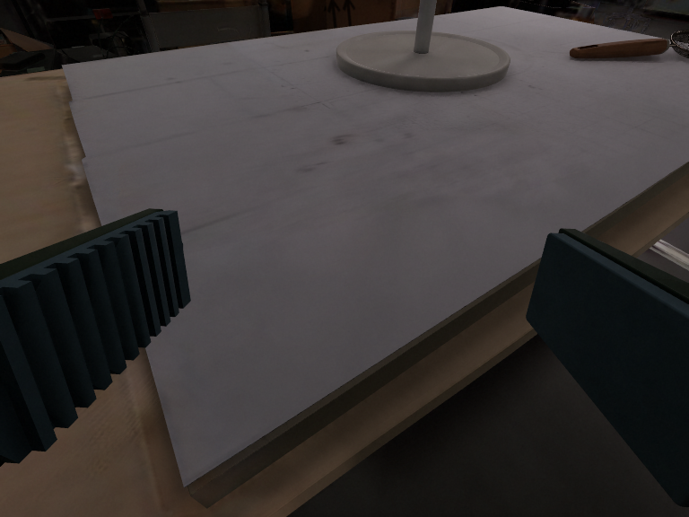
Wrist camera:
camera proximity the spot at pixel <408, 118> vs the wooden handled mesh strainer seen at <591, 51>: spot at pixel <408, 118>
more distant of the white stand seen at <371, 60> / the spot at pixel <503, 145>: white stand seen at <371, 60>
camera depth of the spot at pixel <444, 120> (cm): 30.6
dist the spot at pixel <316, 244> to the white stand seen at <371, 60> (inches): 12.0
